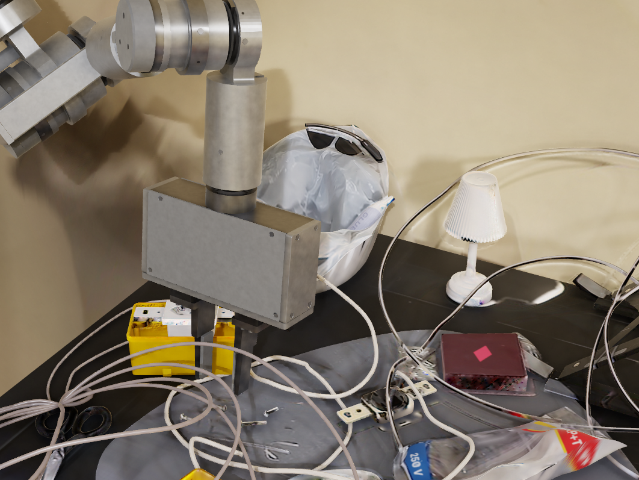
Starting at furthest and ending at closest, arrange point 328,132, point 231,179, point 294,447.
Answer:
point 328,132, point 294,447, point 231,179

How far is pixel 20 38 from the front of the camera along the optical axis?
1.115 m

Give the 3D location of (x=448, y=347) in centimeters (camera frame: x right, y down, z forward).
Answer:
(12.1, 10.1, 108.3)

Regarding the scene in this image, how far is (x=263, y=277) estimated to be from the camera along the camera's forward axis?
925mm

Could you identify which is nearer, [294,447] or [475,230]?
[294,447]

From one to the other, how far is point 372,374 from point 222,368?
0.452ft

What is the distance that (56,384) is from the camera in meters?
1.056

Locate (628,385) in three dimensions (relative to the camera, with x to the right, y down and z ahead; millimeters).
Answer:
(286, 134, 1067)

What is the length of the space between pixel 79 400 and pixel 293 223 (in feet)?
0.903

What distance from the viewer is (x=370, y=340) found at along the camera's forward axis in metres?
1.123

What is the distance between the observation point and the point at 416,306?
1.181m

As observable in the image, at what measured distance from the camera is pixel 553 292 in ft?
3.964

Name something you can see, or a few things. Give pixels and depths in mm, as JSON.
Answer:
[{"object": "electrical component", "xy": [375, 405], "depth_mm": 1012}, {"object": "white mini lamp", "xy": [472, 208], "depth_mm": 1126}, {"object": "grey wire coil", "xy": [47, 404], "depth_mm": 999}, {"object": "dark red small box", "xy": [496, 365], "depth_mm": 1058}]

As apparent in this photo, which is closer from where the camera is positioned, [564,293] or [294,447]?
[294,447]

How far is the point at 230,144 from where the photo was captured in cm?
90.4

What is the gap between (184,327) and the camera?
1.068 m

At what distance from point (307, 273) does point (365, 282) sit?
0.956 ft

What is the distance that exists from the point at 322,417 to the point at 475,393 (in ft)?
0.763
